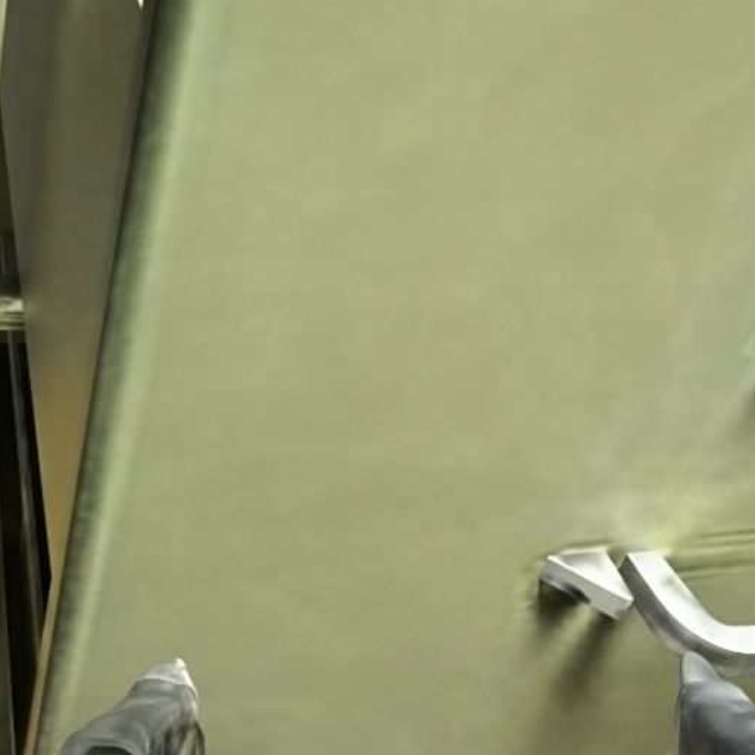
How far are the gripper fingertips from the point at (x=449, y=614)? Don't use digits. seven centimetres
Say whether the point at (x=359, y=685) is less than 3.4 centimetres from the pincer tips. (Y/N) N
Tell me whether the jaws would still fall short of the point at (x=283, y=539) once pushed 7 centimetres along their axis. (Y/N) N
